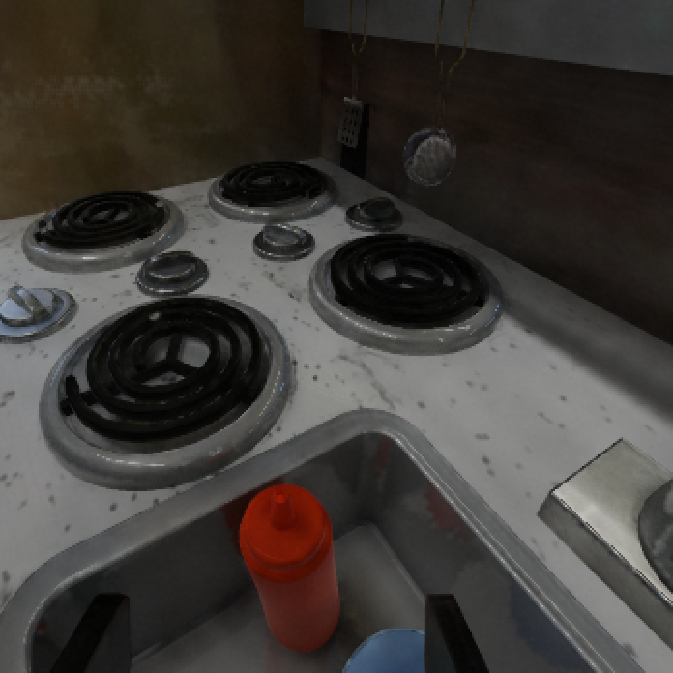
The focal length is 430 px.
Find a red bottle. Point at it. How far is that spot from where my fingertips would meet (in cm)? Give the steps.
Where the fingertips would meet: at (278, 593), depth ≈ 11.5 cm
Red bottle: at (285, 519), depth ≈ 15.0 cm
Ahead = object depth - fingertip depth = 15.0 - 11.5 = 3.5 cm
Right of the fingertips ≈ 0.0 cm
Down from the fingertips ≈ -0.1 cm
Straight-line distance = √(ahead² + right² + down²) = √(3.5² + 0.0² + (-0.1)²) = 3.5 cm
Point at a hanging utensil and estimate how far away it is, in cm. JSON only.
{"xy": [430, 169], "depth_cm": 31.9}
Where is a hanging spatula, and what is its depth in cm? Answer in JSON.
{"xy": [356, 105], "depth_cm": 37.2}
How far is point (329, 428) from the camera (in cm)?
21.7
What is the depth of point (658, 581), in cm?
14.6
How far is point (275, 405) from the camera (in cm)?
21.9
